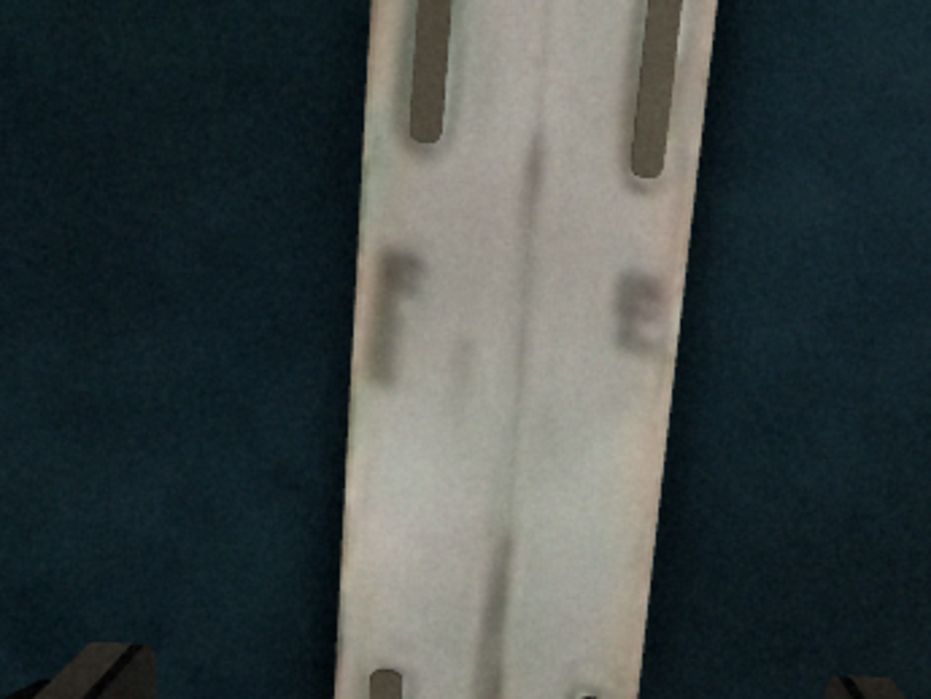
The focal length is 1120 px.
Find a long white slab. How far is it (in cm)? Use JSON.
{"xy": [489, 603], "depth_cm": 21.5}
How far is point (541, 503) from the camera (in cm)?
21.2
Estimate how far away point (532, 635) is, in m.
0.217
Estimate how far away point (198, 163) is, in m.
0.212
